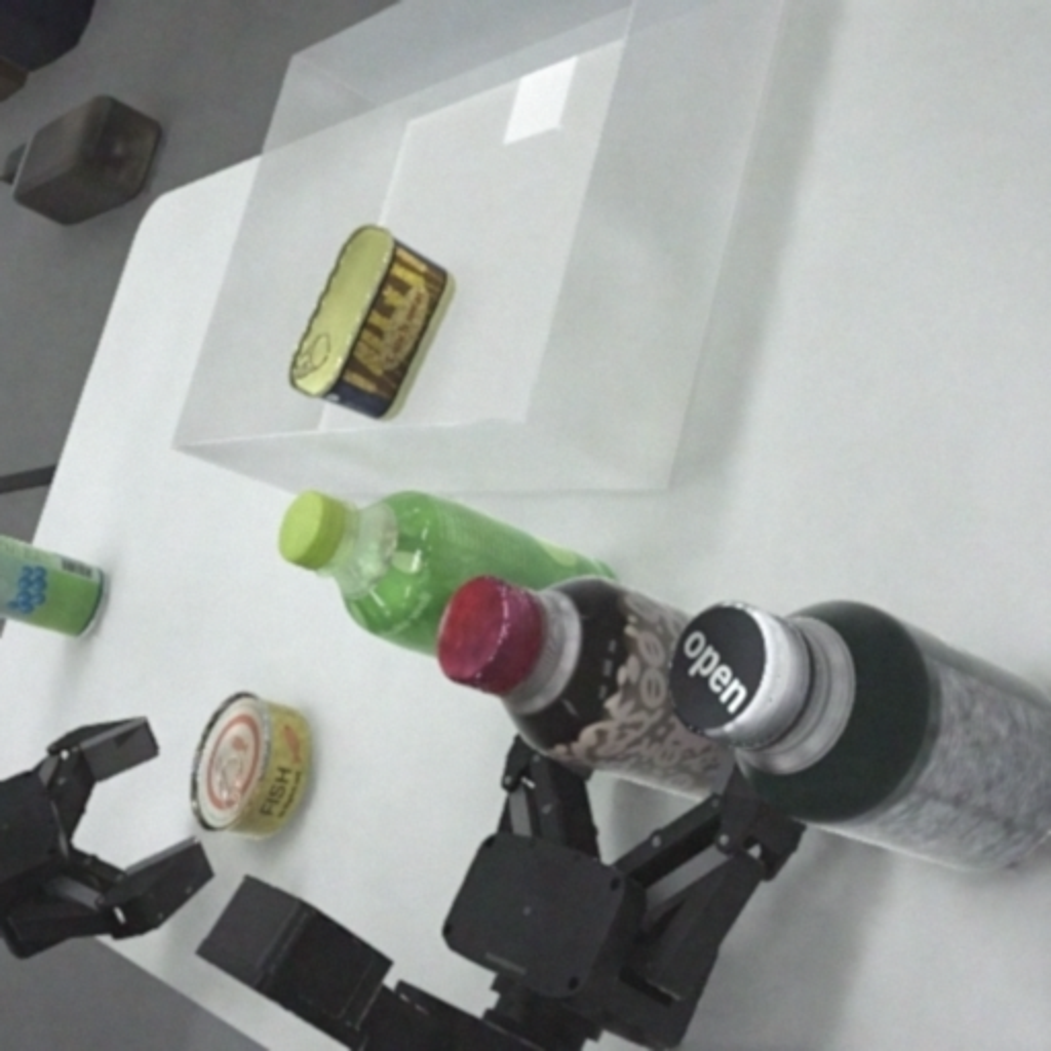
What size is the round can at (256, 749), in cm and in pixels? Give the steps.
True span ≈ 7.4 cm
Endpoints: (229, 833), (273, 700)
Span in pixels = √((273 - 229)² + (833 - 700)²) = 140 px
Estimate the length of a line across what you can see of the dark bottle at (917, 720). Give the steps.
True span ≈ 6.2 cm
Endpoints: (872, 843), (948, 640)
Span in pixels = √((948 - 872)² + (843 - 640)²) = 217 px
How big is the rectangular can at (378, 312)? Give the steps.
True span ≈ 9.7 cm
Endpoints: (336, 405), (409, 246)
Span in pixels = √((409 - 336)² + (405 - 246)²) = 175 px
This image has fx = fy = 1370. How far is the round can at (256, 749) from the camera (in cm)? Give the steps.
Distance from the camera = focal length × true span / span in pixels = 1370 × 7.4 / 140 = 72.4 cm
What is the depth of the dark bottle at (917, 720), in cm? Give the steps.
Distance from the camera = focal length × true span / span in pixels = 1370 × 6.2 / 217 = 39.1 cm
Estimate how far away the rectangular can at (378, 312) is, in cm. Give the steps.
Distance from the camera = focal length × true span / span in pixels = 1370 × 9.7 / 175 = 75.9 cm
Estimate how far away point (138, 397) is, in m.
1.110
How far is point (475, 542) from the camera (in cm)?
54.3
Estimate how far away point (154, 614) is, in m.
0.956
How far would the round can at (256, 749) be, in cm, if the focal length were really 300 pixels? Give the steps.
Distance from the camera = focal length × true span / span in pixels = 300 × 7.4 / 140 = 15.9 cm
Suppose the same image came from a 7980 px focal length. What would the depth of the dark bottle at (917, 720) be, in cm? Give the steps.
Distance from the camera = focal length × true span / span in pixels = 7980 × 6.2 / 217 = 228.0 cm
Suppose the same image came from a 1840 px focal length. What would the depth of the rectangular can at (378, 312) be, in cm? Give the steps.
Distance from the camera = focal length × true span / span in pixels = 1840 × 9.7 / 175 = 102.0 cm
